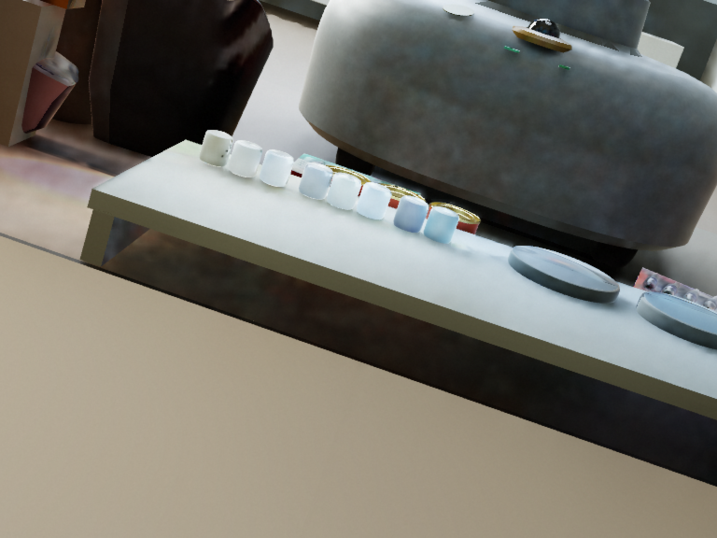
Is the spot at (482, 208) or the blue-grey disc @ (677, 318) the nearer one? The blue-grey disc @ (677, 318) is nearer.
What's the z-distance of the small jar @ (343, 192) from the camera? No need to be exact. Depth: 1.1 m.
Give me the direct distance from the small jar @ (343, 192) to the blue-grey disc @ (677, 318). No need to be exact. The distance is about 0.3 m.
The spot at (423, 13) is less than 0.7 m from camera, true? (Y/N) N
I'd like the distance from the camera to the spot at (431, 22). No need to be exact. It's 1.4 m away.
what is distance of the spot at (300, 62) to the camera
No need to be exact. Roughly 2.5 m.
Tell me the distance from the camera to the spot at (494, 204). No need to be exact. That's 1.4 m.
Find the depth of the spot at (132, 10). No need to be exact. 1.3 m, roughly.
